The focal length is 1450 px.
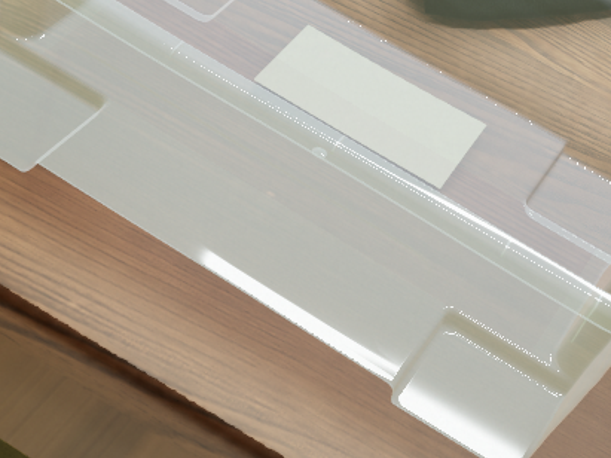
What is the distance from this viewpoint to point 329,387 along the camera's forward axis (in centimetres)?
67.8

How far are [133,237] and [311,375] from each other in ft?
0.370

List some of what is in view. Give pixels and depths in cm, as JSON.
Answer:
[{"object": "clear plastic container", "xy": [266, 9], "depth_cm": 85.0}]

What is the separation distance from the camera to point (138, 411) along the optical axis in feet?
2.090

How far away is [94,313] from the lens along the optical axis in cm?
66.9

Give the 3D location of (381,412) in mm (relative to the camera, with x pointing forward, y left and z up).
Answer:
(676, -35, -86)

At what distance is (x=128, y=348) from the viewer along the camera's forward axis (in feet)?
2.164

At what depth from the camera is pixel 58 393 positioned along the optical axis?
24.85 inches

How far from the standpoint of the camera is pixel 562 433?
27.53 inches

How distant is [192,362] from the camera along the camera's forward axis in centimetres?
66.5

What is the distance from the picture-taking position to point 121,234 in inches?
27.87

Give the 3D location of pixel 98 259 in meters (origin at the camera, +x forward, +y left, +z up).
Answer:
(0.692, 0.099, -0.015)
